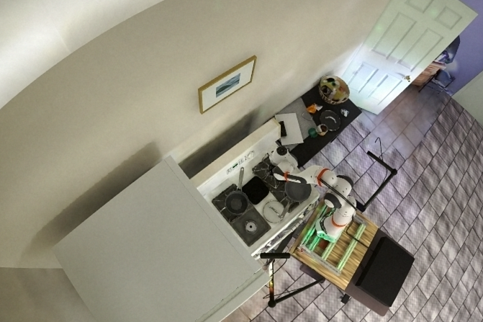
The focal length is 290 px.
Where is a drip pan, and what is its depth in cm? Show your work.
Position in the image: (237, 222)
Endpoints: (239, 236), (262, 216)
Size in the image = sqrt((262 - 239)^2 + (236 - 216)^2) = 30 px
Physical size: about 22.3 cm
Depth = focal length * physical size / size in the image = 290 * 22.3 / 30 = 215.6 cm
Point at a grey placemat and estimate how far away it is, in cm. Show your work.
Position in the image: (296, 107)
Endpoints: (288, 104), (311, 128)
Size in the image = sqrt((311 - 288)^2 + (128 - 104)^2) = 33 px
Physical size: about 30.3 cm
Depth = focal length * physical size / size in the image = 290 * 30.3 / 33 = 266.3 cm
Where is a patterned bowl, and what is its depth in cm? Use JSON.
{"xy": [343, 94], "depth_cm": 257.7}
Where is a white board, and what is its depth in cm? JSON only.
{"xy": [288, 121], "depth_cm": 251.9}
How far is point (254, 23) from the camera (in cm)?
112.1
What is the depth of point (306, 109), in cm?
258.4
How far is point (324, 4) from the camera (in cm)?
135.8
